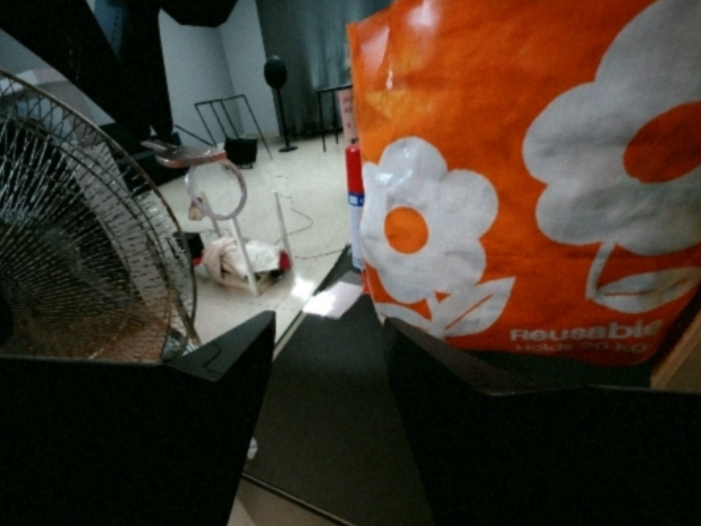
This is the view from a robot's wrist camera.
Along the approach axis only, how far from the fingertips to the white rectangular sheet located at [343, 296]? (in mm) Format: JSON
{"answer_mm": 363}
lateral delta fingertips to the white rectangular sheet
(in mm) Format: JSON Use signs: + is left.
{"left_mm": -48}
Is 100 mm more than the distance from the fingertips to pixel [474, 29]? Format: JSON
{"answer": false}
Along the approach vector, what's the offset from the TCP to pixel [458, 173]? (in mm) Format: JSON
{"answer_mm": 197}
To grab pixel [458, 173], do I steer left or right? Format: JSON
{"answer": "right"}
